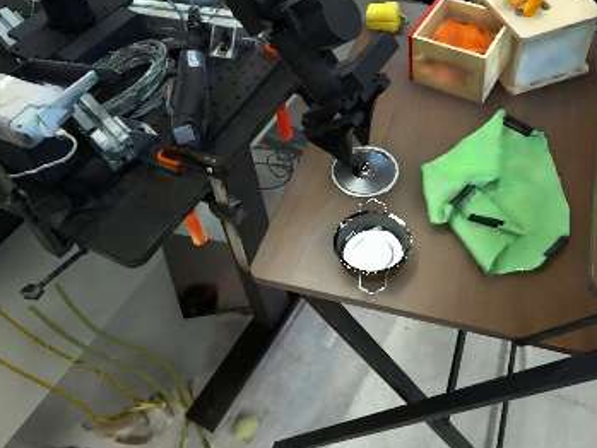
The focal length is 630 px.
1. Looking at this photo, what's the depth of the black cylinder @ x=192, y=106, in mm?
902
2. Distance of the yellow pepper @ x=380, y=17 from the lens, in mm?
1065
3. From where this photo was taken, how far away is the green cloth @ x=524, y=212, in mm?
811
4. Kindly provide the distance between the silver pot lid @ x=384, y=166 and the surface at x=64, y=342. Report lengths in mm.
1065
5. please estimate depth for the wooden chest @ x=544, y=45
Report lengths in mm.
907
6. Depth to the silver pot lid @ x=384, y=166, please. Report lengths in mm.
895
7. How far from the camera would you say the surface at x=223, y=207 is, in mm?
915
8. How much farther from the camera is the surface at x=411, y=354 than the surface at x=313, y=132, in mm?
654
